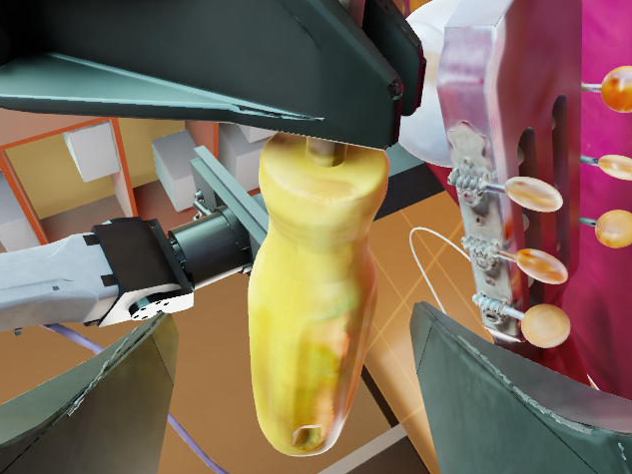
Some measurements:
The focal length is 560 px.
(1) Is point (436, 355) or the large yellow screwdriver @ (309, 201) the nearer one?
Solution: large yellow screwdriver @ (309, 201)
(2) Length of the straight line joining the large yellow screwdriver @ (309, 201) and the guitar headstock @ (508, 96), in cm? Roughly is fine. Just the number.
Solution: 13
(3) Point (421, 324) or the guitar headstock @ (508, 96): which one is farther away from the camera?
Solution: guitar headstock @ (508, 96)
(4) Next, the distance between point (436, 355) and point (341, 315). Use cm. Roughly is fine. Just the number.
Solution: 2
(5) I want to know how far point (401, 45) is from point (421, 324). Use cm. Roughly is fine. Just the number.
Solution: 7
